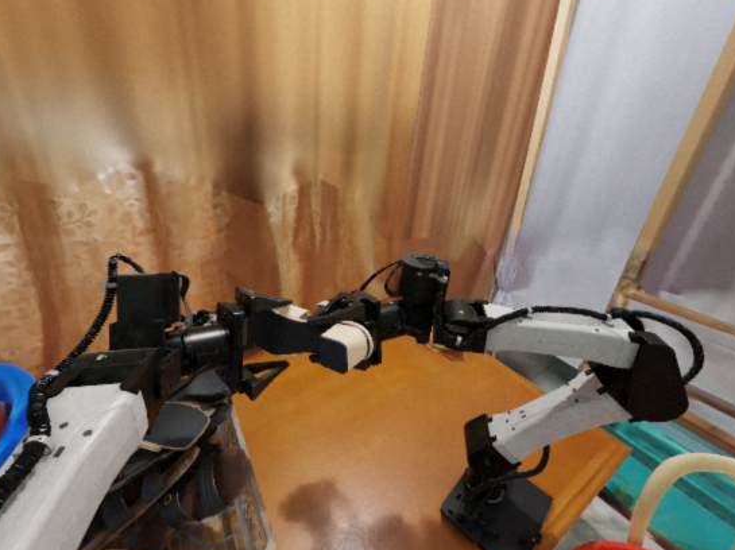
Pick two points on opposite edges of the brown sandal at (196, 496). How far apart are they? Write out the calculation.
Physical size ≈ 22.9 cm
Endpoints: (137, 540), (247, 459)
Apparent size = √((247 - 137)² + (540 - 459)²) = 137 px
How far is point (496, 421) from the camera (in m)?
0.55
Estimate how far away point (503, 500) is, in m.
0.58
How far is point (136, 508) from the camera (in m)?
0.46
